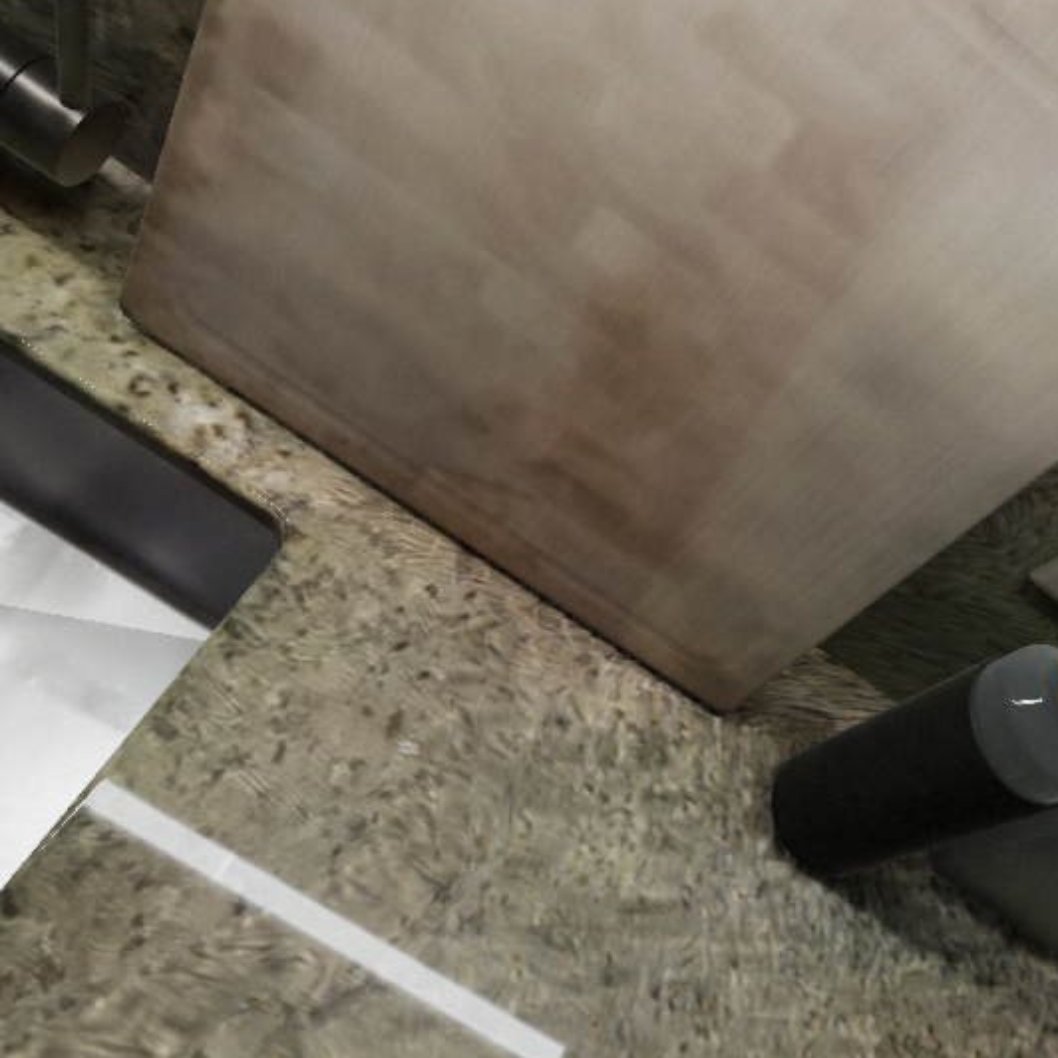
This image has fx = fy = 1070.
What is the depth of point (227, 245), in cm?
48.2
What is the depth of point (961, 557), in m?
0.559
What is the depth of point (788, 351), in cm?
43.8
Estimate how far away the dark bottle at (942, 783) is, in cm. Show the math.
Physical size ~ 6.8 cm
Edges: (903, 700), (968, 837)
Size in pixels = sqrt((968 - 903)**2 + (837 - 700)**2) = 152 px
Distance from the camera = focal length * physical size / size in pixels = 1070 * 6.8 / 152 = 47.9 cm
